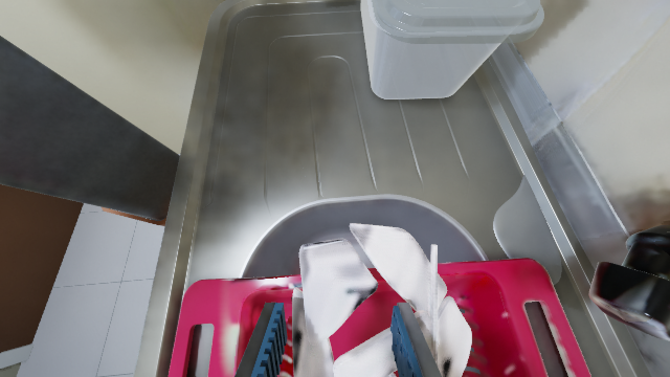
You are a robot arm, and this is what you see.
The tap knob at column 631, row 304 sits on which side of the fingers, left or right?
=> Right
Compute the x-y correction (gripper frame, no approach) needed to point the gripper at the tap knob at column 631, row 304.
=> Right by 21.8 cm and down by 3.2 cm
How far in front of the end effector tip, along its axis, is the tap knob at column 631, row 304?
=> 3.7 cm
